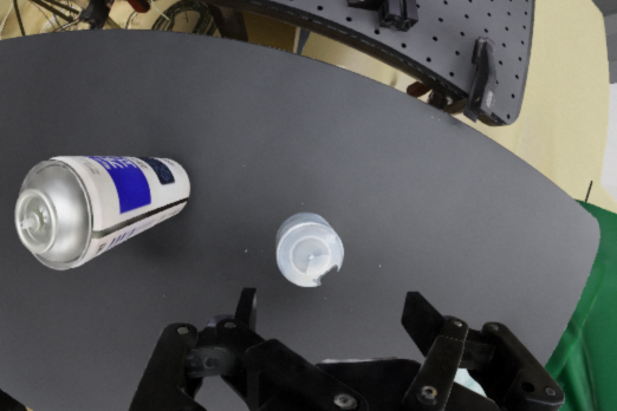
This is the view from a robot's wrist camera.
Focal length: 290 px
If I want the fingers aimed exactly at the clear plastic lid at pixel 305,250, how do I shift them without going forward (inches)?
0.3 inches left and 0.2 inches up
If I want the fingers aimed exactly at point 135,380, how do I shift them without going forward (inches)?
9.3 inches left and 7.9 inches down
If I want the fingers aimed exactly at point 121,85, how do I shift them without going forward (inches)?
7.9 inches left and 6.8 inches up
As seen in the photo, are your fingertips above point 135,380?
yes
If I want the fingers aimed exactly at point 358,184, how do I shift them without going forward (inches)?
1.9 inches right and 2.2 inches up
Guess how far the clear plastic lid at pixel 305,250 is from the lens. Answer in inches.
9.6 inches
